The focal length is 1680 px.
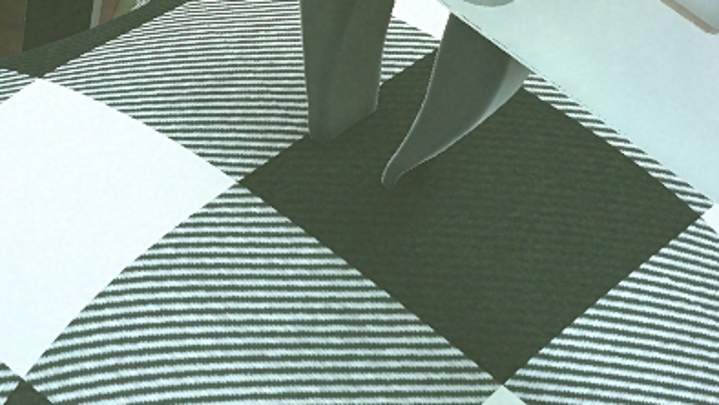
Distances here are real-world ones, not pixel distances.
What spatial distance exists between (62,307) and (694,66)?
0.564ft

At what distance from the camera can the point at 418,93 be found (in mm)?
488

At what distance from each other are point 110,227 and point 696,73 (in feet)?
0.535

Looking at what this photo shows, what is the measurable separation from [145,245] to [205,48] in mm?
82

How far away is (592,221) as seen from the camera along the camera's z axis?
46.4 centimetres

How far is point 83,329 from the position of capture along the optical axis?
0.427 m

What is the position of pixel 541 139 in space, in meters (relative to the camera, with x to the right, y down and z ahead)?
(0.052, -0.018, 0.482)

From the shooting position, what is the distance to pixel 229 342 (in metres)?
0.425

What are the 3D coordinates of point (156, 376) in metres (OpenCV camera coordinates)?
(-0.051, 0.044, 0.420)

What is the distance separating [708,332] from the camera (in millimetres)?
454

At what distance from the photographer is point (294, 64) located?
19.34 inches

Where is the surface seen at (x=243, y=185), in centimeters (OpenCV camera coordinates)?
(-3.1, -0.5, 45.4)

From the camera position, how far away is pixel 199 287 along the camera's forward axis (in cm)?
43.3

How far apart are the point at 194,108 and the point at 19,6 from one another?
1.434 ft

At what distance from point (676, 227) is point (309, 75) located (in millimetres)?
112

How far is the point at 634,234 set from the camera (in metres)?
0.465

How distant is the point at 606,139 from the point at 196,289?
132 millimetres

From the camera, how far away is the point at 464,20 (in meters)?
0.396
